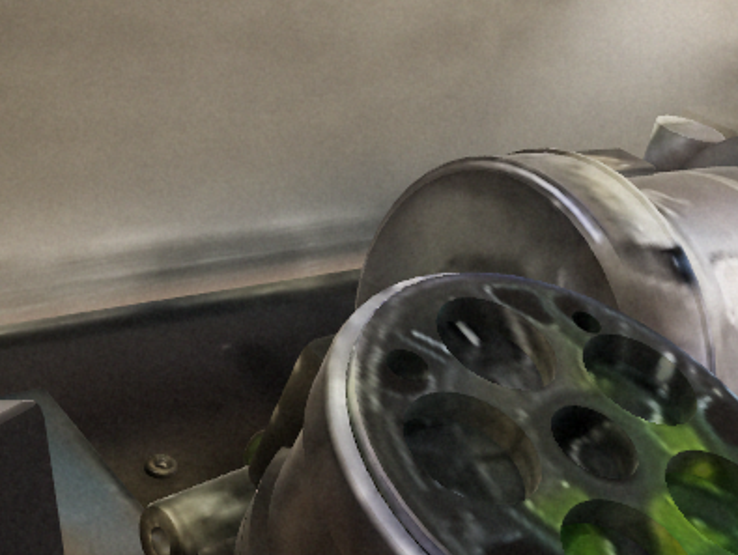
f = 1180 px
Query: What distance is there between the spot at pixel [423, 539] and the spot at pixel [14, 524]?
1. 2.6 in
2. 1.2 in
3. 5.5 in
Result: 3.
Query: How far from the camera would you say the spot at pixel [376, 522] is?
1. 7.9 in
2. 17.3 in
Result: 1.
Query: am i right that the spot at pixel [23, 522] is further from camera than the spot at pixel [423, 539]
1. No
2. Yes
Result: 1.
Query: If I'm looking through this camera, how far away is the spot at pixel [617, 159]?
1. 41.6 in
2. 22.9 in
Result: 2.
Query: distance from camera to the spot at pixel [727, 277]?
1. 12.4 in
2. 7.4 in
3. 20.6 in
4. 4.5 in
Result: 3.
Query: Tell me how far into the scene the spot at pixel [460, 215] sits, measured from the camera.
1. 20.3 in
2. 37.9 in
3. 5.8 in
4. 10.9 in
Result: 1.
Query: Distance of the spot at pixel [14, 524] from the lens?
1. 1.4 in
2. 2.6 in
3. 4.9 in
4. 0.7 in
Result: 2.
